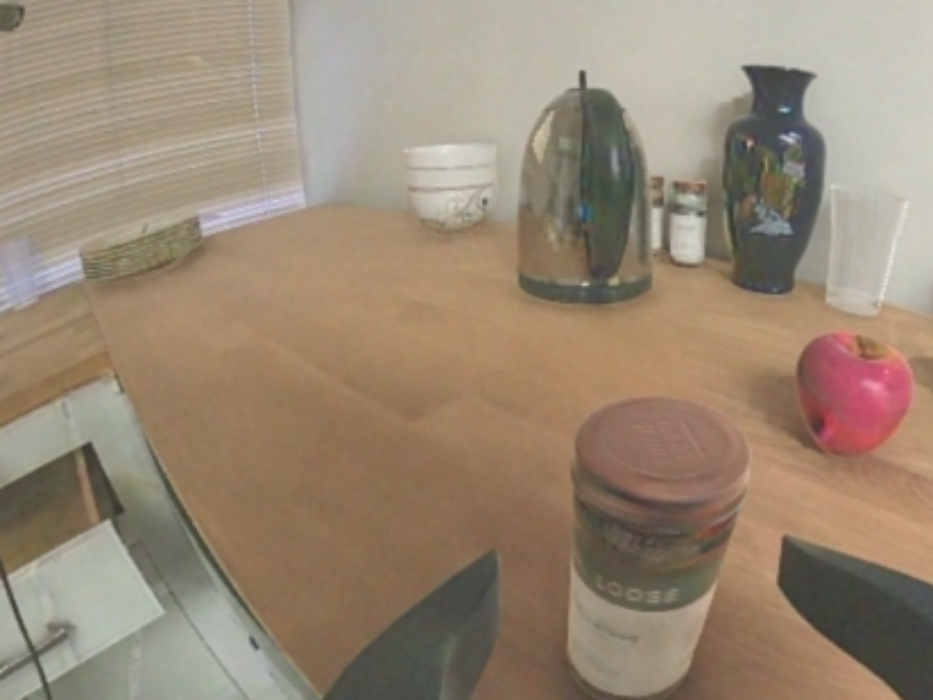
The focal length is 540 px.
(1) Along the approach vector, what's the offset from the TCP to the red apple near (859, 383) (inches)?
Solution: 4.7in or so.
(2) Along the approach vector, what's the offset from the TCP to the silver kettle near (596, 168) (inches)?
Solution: 11.4in or so.
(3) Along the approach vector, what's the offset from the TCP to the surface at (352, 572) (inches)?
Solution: 3.4in or so.
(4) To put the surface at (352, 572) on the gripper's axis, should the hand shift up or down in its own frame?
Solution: For pointing at the surface at (352, 572), the required vertical shift in the gripper's frame is down.
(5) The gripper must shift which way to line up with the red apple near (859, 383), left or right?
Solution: Confirmed: right.
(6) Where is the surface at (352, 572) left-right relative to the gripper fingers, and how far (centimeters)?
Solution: Close to 12.1cm to the left.
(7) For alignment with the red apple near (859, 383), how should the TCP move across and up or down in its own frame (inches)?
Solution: It's 5.6in to the right and 1.9in up in the gripper's frame.
